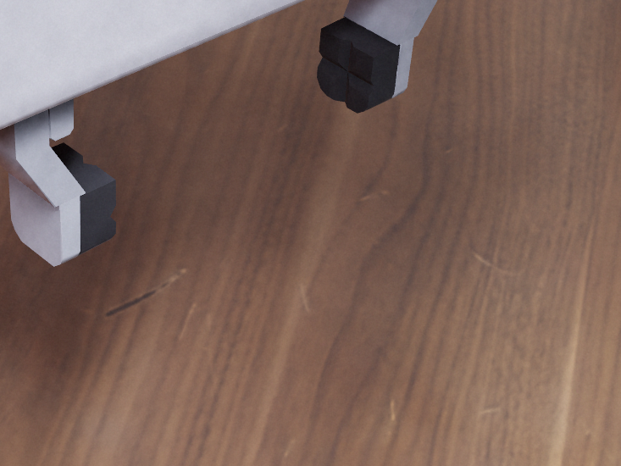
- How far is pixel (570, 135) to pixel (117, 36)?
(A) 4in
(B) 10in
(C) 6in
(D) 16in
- D
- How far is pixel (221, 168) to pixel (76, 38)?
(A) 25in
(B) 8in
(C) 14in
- C
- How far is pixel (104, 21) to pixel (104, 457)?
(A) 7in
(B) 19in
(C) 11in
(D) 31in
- C
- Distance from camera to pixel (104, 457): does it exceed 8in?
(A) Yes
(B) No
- A
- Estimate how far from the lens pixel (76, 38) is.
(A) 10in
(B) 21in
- A
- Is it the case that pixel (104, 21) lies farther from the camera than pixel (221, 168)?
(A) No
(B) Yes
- A
